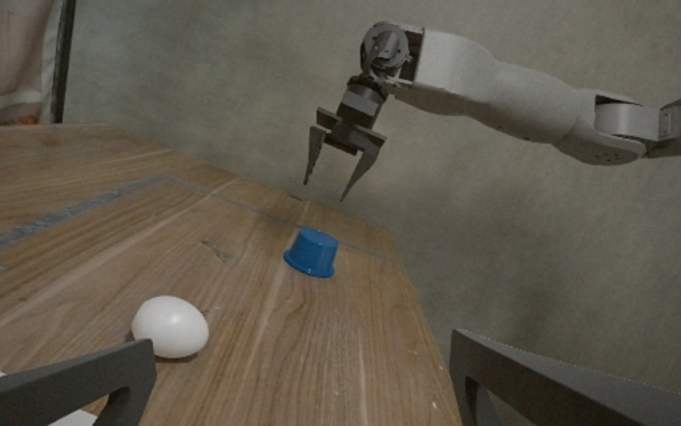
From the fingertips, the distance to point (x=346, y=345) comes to 33.0 centimeters.
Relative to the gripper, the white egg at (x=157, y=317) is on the left.
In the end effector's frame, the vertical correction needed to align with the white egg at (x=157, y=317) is 7.8 centimeters down.
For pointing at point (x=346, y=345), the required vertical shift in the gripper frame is down.
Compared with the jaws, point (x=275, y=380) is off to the left.
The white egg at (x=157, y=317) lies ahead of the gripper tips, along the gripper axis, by 16.5 centimeters.
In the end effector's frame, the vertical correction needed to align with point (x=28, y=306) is 7.7 centimeters down.
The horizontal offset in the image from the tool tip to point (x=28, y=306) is 23.0 centimeters to the left.
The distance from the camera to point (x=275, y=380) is 34.2 centimeters.
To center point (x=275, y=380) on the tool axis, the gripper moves 4.3 centimeters to the left and 15.0 centimeters down.
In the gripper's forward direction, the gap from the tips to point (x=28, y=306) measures 17.8 centimeters.
